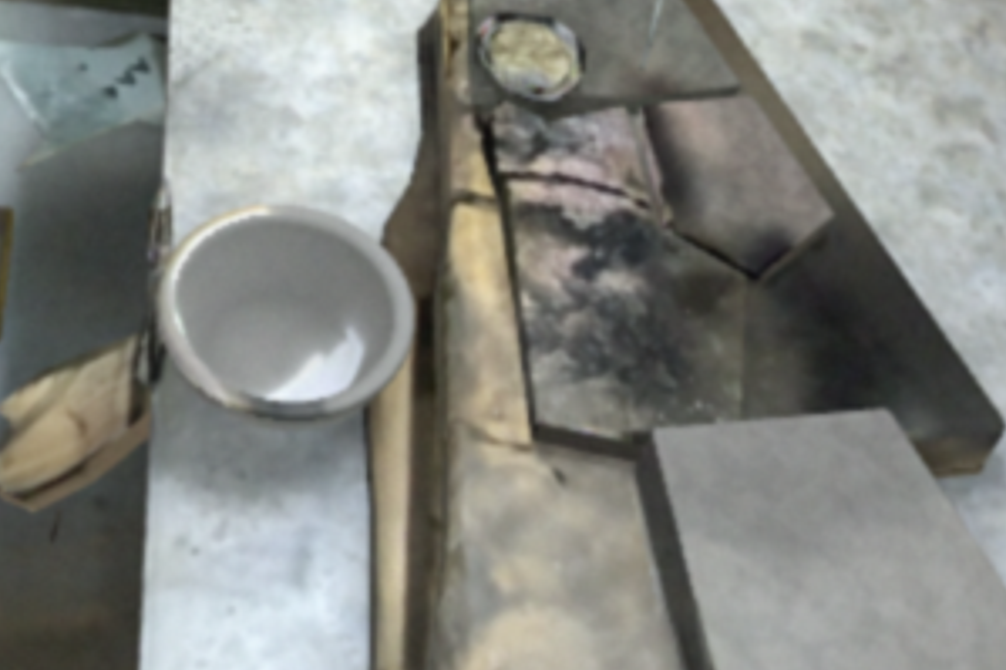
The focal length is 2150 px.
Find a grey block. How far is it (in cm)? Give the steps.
Position in the image: (758, 550)
Edge pixels: (669, 616), (1005, 585)
Size in pixels = √((1005 − 669)² + (616 − 585)²) = 337 px
Actual size ≈ 10.7 cm
Depth = focal length × actual size / size in pixels = 2150 × 10.7 / 337 = 68.3 cm
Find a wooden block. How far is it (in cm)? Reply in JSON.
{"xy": [65, 442], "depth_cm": 78.8}
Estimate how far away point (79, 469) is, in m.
0.780
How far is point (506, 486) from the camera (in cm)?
71.9
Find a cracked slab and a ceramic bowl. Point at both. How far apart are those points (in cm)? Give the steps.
Cracked slab: at (597, 382), depth ≈ 73.5 cm
Ceramic bowl: at (250, 338), depth ≈ 77.2 cm
Gap in the image plane ≈ 11.9 cm
Depth gap = 77.2 − 73.5 = 3.7 cm
Total distance = √(gap in the image plane² + depth gap²) = √(11.9² + 3.7²) = 12.5 cm
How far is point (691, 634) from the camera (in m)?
0.675
